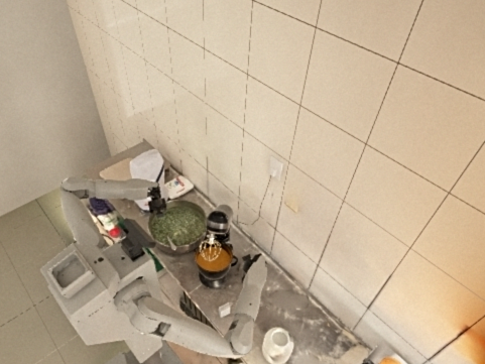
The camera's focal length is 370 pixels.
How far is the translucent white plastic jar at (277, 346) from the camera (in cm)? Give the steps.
Actual size ~ 15.7 cm
Edge pixels: (262, 346), (293, 346)
Size in the image = 293 - 262 = 31 px
Depth = focal length * actual size / size in the image = 370 * 15.7 / 31 = 187.4 cm
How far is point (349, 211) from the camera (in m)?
1.62
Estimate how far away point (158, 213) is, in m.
2.10
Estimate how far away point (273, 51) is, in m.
1.52
